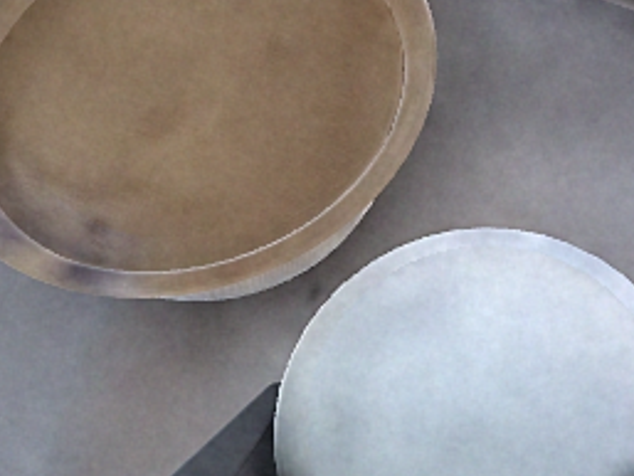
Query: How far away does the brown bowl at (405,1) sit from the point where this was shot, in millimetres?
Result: About 274 mm.
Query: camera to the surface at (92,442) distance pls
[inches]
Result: About 11.2 in.
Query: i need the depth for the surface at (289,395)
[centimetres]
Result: About 9.6 cm.
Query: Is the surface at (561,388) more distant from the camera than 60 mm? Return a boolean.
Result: True
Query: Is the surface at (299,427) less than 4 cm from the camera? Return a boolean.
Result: False
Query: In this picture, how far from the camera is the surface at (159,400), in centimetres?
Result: About 28.7 cm.
